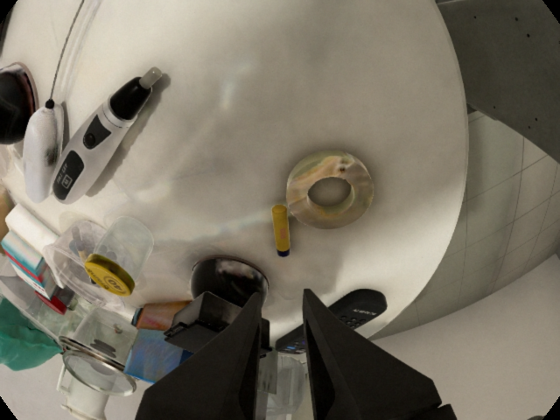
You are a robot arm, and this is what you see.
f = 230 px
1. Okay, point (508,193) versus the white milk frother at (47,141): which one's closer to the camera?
The white milk frother at (47,141) is nearer.
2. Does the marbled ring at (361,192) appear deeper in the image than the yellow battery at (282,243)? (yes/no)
No
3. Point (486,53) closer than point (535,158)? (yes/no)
Yes
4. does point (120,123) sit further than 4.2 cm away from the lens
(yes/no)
Yes
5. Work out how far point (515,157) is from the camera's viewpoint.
That's 76.1 cm.
